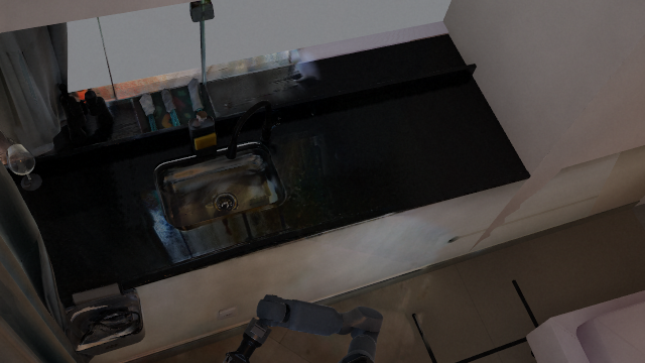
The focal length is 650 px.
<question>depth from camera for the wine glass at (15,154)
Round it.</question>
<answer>8 ft.</answer>
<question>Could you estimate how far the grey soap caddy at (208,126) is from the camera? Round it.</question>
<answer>8 ft.</answer>
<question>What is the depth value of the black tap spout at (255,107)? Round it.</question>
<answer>8 ft.</answer>
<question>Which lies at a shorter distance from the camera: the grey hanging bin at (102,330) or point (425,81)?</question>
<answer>The grey hanging bin at (102,330).</answer>
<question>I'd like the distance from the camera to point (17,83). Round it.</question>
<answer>7 ft.</answer>
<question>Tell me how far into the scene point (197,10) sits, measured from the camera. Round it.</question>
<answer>8 ft.</answer>
